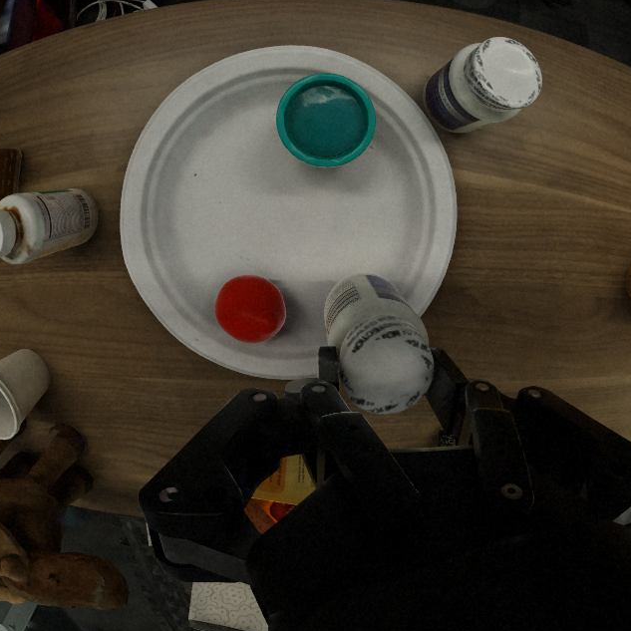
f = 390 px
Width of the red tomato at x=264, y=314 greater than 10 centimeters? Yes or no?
no
